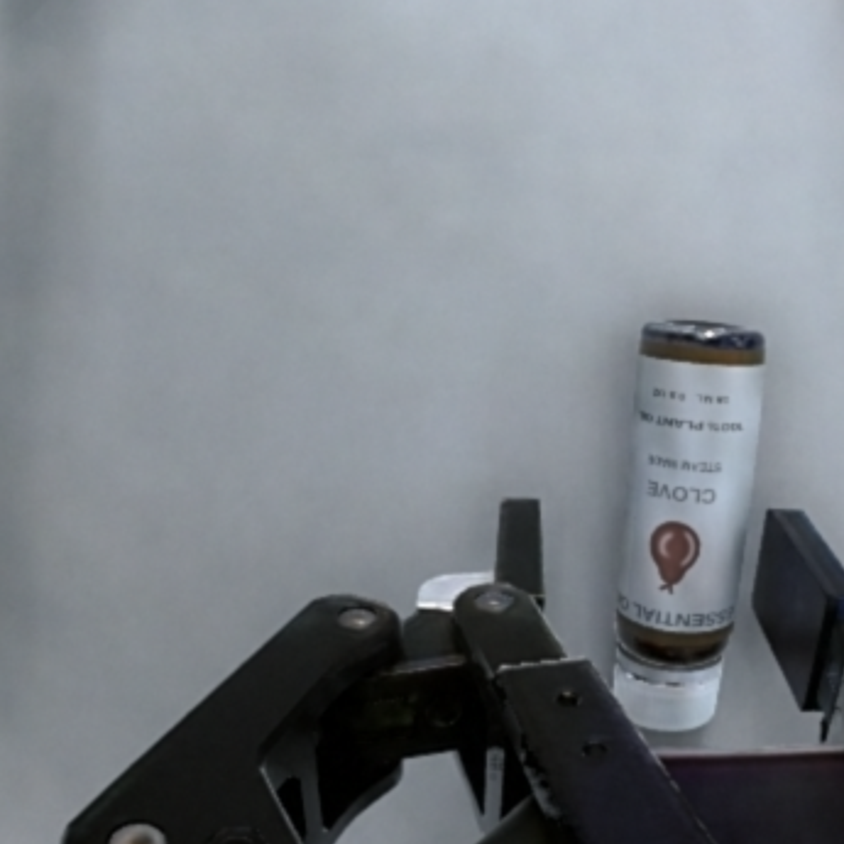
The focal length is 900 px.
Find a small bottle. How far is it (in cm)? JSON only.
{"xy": [708, 468], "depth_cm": 15.4}
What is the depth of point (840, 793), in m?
0.09
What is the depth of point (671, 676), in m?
0.16
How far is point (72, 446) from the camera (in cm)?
18.2
